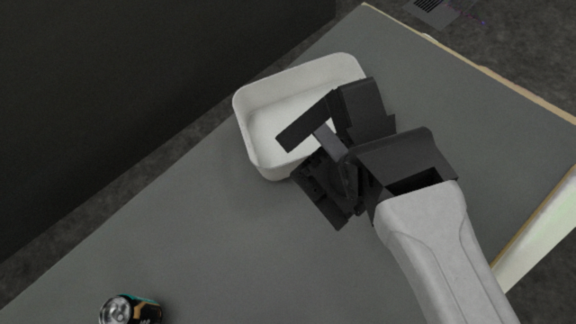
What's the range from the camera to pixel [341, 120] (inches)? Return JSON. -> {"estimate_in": 15.0}
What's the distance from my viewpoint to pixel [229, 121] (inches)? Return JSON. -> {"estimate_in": 34.5}
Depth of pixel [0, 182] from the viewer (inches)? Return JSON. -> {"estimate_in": 53.4}
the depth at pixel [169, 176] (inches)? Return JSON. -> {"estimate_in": 32.8}
